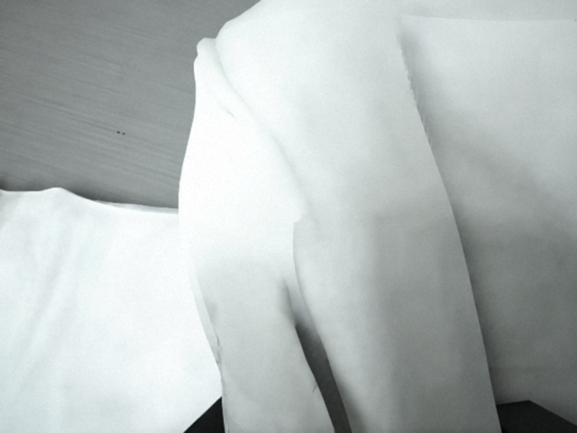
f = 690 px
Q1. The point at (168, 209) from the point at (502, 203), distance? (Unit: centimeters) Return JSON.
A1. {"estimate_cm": 28.9}

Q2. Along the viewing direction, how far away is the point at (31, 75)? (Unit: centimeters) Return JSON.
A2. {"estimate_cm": 42.2}

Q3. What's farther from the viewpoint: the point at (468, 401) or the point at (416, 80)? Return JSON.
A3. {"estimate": "point at (416, 80)"}

